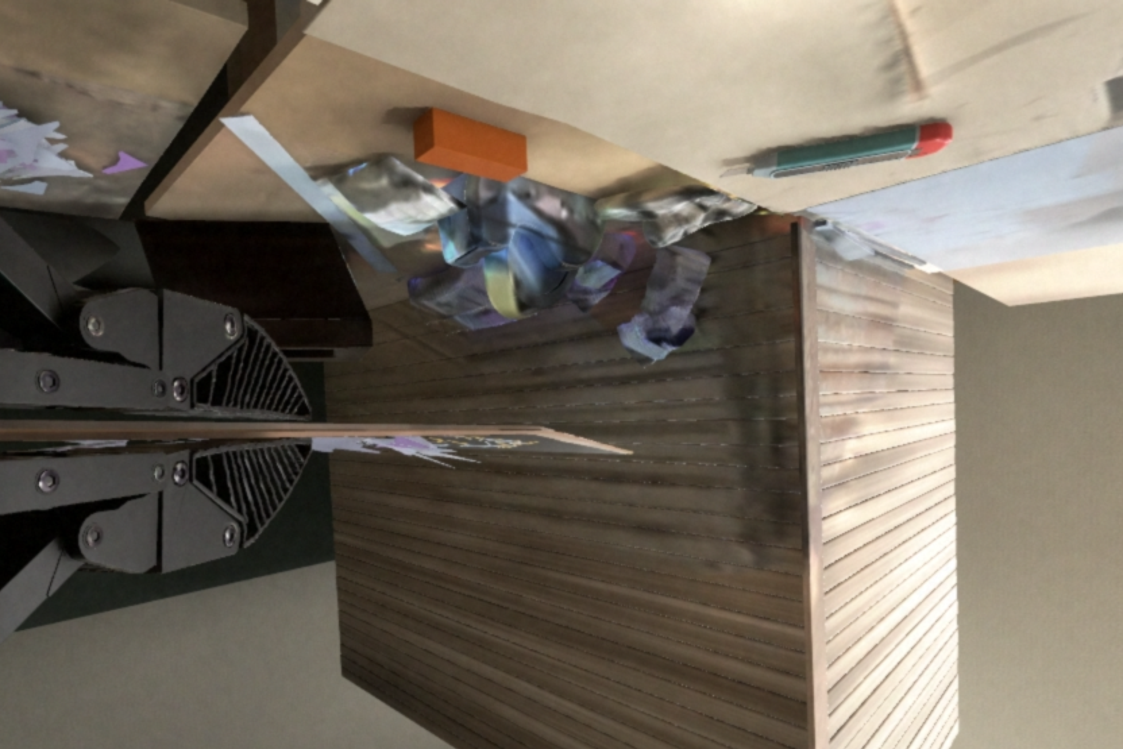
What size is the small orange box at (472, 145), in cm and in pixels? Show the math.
Physical size ≈ 9.7 cm
Opposite edges: (413, 131), (527, 159)
Size in the image = sqrt((527 - 413)^2 + (159 - 131)^2) = 117 px
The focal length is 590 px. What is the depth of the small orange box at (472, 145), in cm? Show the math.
Depth = focal length * physical size / size in the image = 590 * 9.7 / 117 = 48.9 cm
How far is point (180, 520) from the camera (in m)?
0.12
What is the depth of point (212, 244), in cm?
66.7
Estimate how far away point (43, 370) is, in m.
0.09
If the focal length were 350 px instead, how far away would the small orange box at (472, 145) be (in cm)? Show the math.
Depth = focal length * physical size / size in the image = 350 * 9.7 / 117 = 29.0 cm
